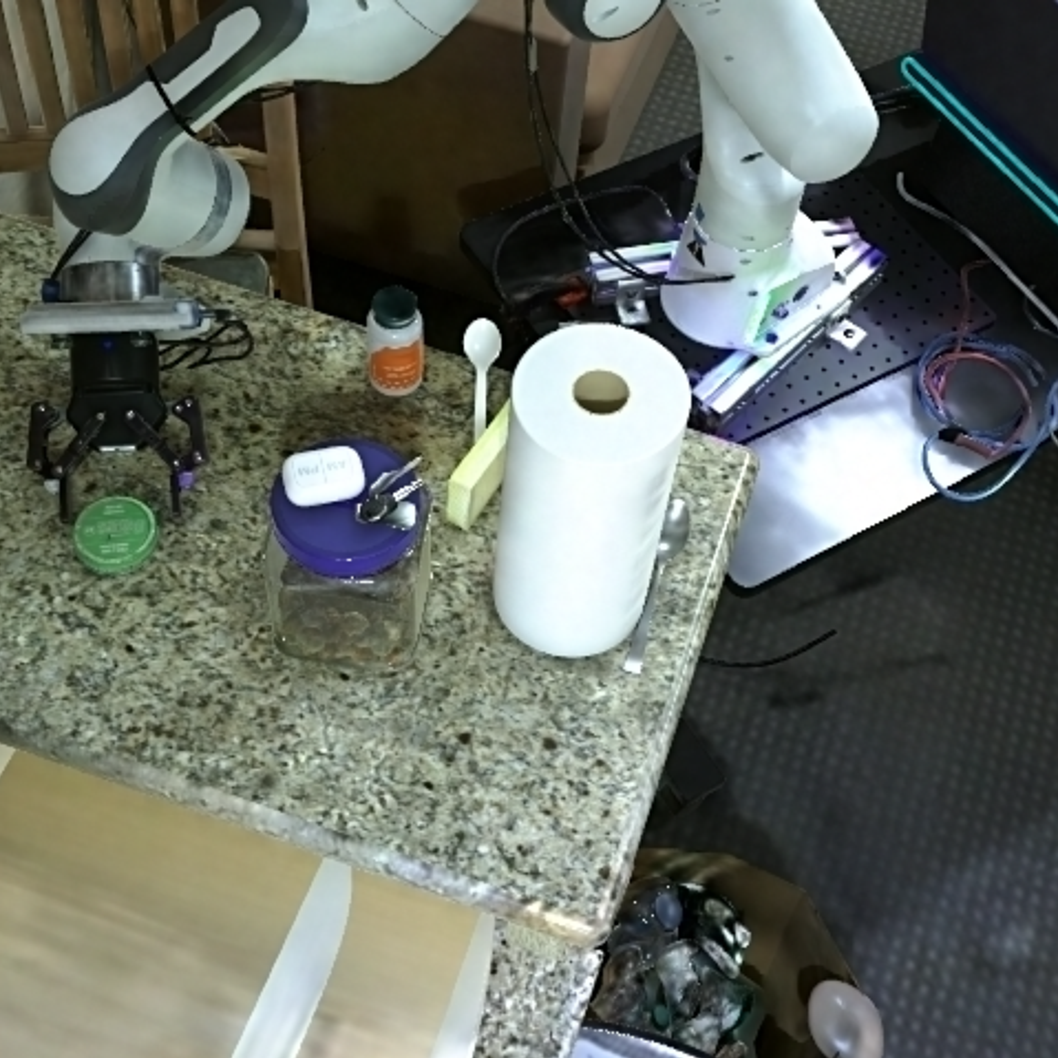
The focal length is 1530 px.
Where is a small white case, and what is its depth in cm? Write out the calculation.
Location: (319, 482)
Endpoints: (282, 483), (362, 469)
Apparent span = sqrt((362 - 282)**2 + (483 - 469)**2) = 81 px
Real span ~ 6.0 cm
Distance = focal length * real span / apparent span = 1530 * 6.0 / 81 = 113.3 cm
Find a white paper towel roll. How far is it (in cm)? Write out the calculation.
Location: (593, 562)
Endpoints: (503, 470), (666, 509)
Apparent span = sqrt((666 - 503)**2 + (509 - 470)**2) = 168 px
Real span ~ 12.8 cm
Distance = focal length * real span / apparent span = 1530 * 12.8 / 168 = 116.6 cm
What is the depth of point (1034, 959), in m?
2.182
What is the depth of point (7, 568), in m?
1.304
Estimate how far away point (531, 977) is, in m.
1.258
